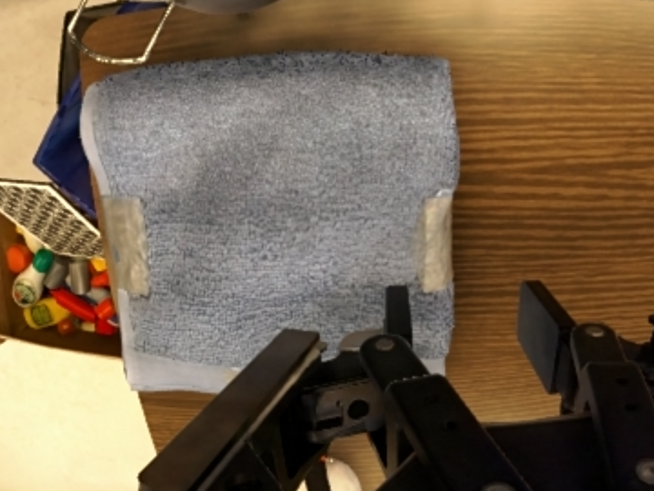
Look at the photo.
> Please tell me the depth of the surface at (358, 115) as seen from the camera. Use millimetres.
200 mm
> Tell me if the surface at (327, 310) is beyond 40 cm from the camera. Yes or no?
no
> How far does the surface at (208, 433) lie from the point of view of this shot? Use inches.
3.3 in
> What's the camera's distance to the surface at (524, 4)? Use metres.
0.207 m
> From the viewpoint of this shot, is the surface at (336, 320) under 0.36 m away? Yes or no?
yes
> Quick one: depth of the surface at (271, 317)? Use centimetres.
23.8 cm
